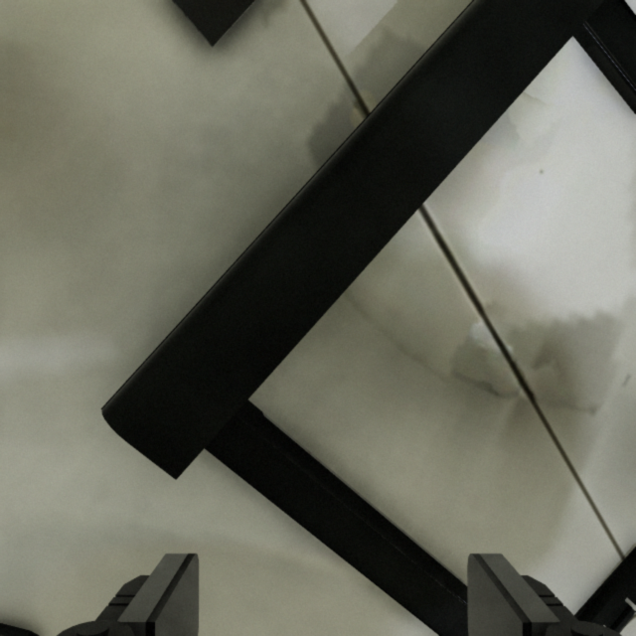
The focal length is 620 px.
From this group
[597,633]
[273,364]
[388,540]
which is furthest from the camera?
[388,540]

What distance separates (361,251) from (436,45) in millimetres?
72

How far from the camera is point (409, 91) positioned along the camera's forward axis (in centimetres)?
19.6

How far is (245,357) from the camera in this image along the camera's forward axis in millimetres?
192

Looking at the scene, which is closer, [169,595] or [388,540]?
[169,595]

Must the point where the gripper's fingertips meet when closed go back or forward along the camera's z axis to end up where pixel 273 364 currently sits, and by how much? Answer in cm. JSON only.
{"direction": "forward", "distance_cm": 5.3}

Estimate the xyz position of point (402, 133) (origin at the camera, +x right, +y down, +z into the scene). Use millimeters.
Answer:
(27, -58, 194)

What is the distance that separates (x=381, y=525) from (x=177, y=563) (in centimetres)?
16.0

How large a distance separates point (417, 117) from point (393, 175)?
20mm

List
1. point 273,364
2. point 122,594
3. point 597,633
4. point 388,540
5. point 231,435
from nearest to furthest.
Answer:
point 597,633
point 122,594
point 273,364
point 231,435
point 388,540

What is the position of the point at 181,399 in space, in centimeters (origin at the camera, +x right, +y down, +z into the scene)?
(-4.2, 2.5, 18.9)

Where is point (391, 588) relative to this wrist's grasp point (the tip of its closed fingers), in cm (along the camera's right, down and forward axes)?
(3.0, 5.9, 14.0)

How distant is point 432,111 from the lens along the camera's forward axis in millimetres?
196

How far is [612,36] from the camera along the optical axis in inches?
10.67

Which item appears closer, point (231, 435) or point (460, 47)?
point (460, 47)

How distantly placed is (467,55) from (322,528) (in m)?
0.194

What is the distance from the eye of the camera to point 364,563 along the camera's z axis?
276 mm

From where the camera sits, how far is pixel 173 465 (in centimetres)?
19.1

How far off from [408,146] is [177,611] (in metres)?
0.144

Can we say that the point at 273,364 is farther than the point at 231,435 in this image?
No

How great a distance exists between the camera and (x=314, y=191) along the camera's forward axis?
0.195 metres

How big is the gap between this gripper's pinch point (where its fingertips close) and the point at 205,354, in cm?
8.1

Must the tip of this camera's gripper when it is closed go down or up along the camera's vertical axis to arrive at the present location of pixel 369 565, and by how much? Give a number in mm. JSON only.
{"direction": "down", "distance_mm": 47}

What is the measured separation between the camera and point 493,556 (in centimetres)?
13.7

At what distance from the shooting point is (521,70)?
200 millimetres

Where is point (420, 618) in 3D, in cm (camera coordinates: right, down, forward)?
(4.7, 13.8, 28.6)

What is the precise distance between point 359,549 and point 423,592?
4.0cm
